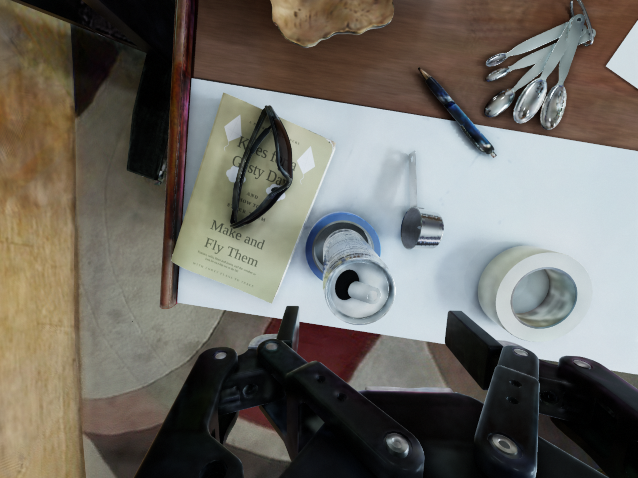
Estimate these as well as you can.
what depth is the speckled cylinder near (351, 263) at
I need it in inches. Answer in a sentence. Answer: The depth of the speckled cylinder near (351, 263) is 7.8 inches.
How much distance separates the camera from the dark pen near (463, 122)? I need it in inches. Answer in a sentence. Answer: Looking through the camera, the dark pen near (463, 122) is about 12.3 inches away.
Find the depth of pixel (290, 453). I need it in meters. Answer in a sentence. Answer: In camera coordinates, pixel (290, 453) has a depth of 0.088 meters.
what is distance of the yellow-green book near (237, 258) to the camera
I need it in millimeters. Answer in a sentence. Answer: The distance between the lens and the yellow-green book near (237, 258) is 321 millimeters.
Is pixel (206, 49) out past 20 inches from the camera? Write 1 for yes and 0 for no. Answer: 0
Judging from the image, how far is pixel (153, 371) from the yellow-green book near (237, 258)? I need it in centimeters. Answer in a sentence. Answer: Taking depth into account, pixel (153, 371) and the yellow-green book near (237, 258) are 78.1 centimeters apart.
